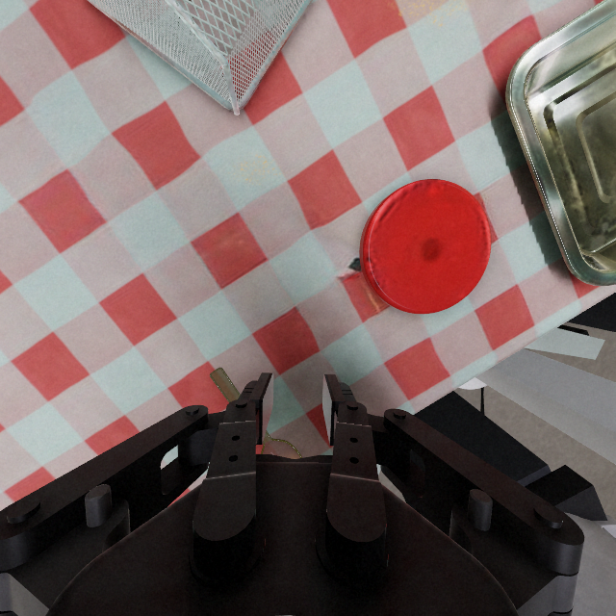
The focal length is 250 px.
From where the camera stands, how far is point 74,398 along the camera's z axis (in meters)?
0.20

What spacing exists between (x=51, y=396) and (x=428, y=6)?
1.284ft

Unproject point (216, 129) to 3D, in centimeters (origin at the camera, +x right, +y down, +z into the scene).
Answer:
(-6.3, -12.2, 17.1)

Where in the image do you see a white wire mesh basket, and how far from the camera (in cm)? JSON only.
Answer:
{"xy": [221, 58], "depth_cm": 13.1}

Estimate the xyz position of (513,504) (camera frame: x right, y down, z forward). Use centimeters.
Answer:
(5.1, 4.9, 6.2)

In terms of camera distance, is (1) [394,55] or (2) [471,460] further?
(1) [394,55]

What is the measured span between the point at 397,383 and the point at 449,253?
0.11 metres

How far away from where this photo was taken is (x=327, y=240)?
0.620 feet

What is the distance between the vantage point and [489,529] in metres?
0.06

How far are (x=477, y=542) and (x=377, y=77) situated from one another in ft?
0.80

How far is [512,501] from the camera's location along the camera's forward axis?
0.06 meters

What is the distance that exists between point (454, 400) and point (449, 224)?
29.1 centimetres

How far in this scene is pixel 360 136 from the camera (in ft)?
0.58

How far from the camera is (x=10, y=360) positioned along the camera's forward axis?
0.19 m

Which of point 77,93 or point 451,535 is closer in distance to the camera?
point 451,535

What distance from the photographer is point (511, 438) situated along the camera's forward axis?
280mm

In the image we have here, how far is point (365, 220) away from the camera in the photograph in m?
0.19

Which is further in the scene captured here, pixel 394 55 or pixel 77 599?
pixel 394 55

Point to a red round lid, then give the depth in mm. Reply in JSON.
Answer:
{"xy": [422, 250], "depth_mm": 181}
